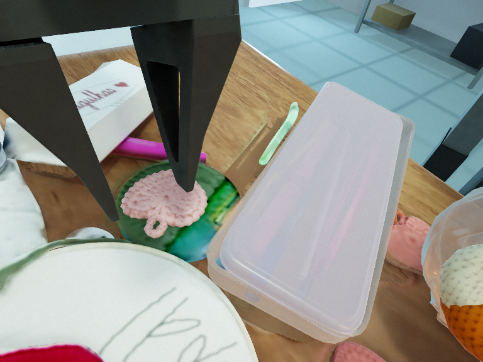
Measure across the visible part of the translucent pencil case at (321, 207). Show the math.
True size ≈ 8.2 cm
Opposite edges: (260, 174), (388, 243)
Apparent size = √((388 − 260)² + (243 − 174)²) = 145 px
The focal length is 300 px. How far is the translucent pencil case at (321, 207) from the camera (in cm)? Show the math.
Distance from the camera = focal length × true size ÷ apparent size = 300 × 8.2 ÷ 145 = 17.0 cm
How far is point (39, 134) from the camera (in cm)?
8.7
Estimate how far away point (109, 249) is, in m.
0.156
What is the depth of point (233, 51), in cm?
10.7
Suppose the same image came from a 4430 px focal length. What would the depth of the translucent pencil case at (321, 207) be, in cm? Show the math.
Distance from the camera = focal length × true size ÷ apparent size = 4430 × 8.2 ÷ 145 = 250.5 cm
